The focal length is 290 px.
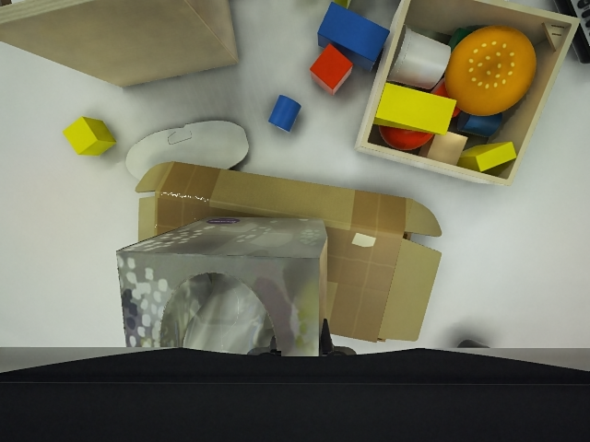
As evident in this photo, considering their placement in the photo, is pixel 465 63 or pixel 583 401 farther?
pixel 465 63

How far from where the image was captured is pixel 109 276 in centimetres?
37.4

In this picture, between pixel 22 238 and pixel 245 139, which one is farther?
pixel 22 238

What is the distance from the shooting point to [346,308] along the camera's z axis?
29.8 centimetres

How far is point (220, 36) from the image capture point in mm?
257

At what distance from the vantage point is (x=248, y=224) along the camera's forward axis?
24.5 cm

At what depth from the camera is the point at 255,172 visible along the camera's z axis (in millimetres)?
330

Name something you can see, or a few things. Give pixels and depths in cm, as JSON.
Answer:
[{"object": "long yellow block", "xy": [397, 102], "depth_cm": 24.5}, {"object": "red block", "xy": [323, 74], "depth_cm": 27.8}, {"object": "toy burger bun", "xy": [501, 61], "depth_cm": 23.9}, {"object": "blue block", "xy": [354, 46], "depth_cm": 27.0}, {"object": "small yellow block", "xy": [491, 158], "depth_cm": 24.5}]

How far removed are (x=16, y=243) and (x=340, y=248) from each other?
417 millimetres

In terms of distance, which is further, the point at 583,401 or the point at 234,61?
the point at 234,61

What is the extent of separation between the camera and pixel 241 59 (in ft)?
1.016

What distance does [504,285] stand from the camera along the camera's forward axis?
326 mm

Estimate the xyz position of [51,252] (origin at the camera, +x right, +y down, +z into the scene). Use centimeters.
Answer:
(-31.4, 4.1, 37.6)

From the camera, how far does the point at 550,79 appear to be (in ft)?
0.758

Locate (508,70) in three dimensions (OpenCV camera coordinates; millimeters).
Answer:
(175, -124, 240)

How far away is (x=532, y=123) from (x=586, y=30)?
4.29 inches

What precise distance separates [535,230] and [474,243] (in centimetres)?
6.2

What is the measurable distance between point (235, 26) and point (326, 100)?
12.2 cm
